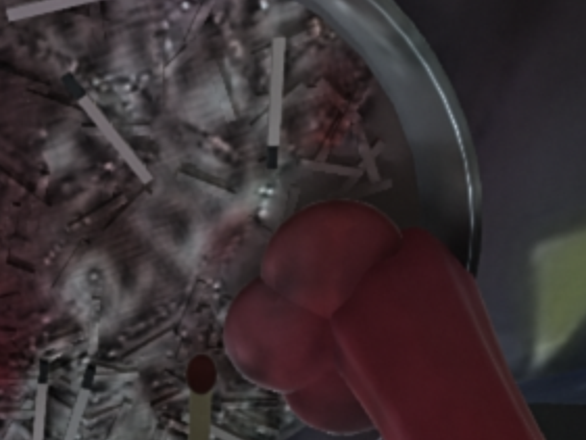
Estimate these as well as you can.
(1) Checking: how far is the wooden match near (x=199, y=380) from my camera right now? Report lengths in cm.
Solution: 9.0 centimeters from the camera.
(2) Checking: how far is the burnt match near (x=274, y=101) from my camera right now? Report lengths in cm.
Solution: 18.6 centimeters from the camera.
(3) Checking: how far is the spot at (x=330, y=228) from my camera right now? Report lengths in cm.
Solution: 19.3 centimeters from the camera.
